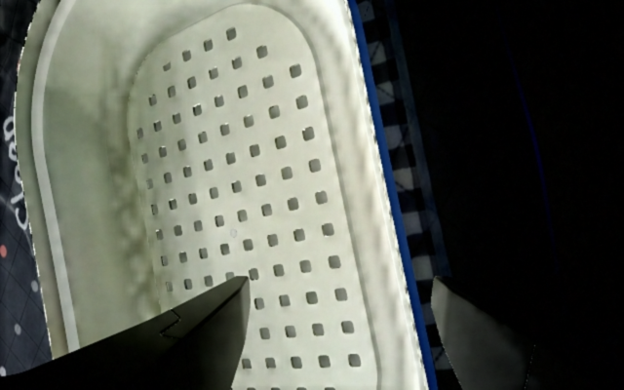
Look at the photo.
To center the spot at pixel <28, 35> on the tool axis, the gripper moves 16 cm left and 6 cm up.
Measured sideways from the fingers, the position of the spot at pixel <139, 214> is 12 cm left.
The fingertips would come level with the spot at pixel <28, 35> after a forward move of 15 cm.
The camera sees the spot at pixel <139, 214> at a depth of 29 cm.
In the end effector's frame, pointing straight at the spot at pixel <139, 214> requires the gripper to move down.
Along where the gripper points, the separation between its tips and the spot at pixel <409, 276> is 2 cm.
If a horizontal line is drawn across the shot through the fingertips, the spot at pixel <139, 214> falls above it.
